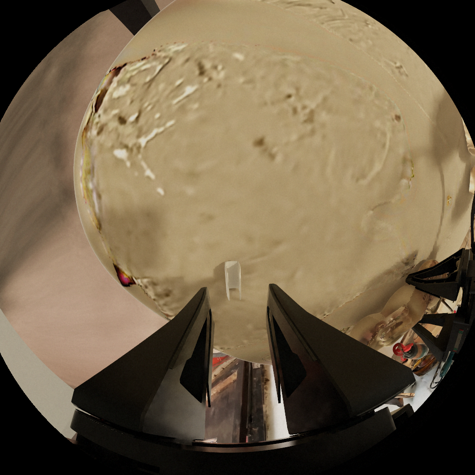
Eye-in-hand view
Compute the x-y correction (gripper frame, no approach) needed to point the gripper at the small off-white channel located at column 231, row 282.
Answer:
Aligning the claw with the small off-white channel located at column 231, row 282 in the gripper frame takes 3 millimeters left and 17 millimeters down.
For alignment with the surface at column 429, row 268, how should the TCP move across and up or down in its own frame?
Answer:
The alignment correction needed for the surface at column 429, row 268 in the end effector's frame is 222 millimeters right and 15 millimeters down.
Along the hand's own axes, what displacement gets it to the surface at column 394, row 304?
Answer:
That's 172 millimeters right, 55 millimeters down and 11 millimeters forward.
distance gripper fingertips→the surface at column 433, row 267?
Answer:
226 millimeters away.
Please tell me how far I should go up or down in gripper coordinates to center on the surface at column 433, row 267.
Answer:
The up/down offset of the surface at column 433, row 267 from the tool axis, in the end effector's frame, is 12 millimeters down.
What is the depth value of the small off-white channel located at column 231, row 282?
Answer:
About 131 millimeters.
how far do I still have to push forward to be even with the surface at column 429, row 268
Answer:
13 millimeters forward.
